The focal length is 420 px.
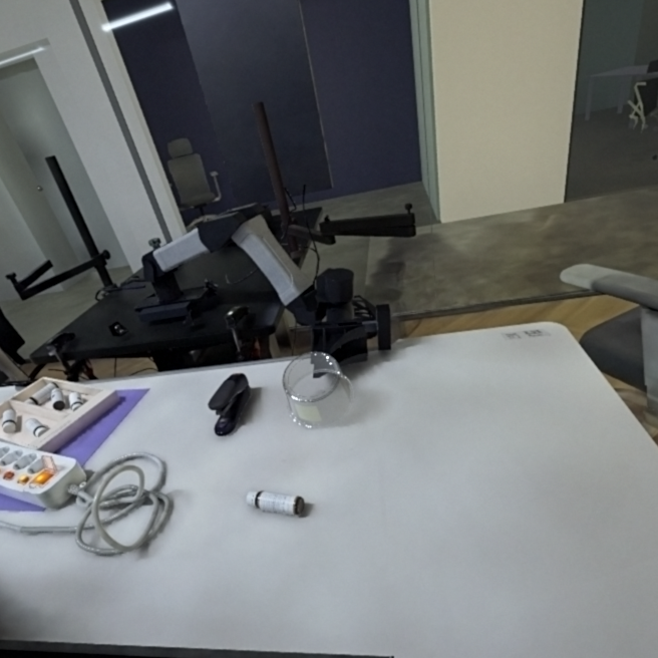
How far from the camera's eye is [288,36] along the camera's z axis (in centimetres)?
195.9

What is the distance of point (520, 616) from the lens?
38.1 cm

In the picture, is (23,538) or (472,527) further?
(23,538)

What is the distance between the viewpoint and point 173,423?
2.532 feet

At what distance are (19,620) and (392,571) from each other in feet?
1.487

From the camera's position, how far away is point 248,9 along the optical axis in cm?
192.7

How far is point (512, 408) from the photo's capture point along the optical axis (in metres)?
0.636

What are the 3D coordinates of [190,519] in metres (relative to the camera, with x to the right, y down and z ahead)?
(-0.195, 0.270, 0.559)

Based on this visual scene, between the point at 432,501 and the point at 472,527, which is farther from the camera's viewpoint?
the point at 432,501

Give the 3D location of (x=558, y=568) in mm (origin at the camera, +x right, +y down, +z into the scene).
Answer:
(232, 247, 415)

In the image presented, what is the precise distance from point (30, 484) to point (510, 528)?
2.258 ft

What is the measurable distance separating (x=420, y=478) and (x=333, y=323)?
0.338 meters

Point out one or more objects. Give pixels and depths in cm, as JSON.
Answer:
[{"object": "purple sheet", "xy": [96, 429], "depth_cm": 80.1}, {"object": "light grey power cord", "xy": [81, 527], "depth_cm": 54.8}, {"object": "white power strip", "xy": [53, 480], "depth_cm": 62.3}, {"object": "clear plastic cup", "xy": [310, 392], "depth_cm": 64.4}]

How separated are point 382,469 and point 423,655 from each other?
0.766 ft

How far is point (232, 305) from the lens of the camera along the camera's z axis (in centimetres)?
113.7

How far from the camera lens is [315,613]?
1.364ft

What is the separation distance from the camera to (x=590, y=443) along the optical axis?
1.802 ft

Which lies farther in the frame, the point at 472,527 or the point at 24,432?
the point at 24,432
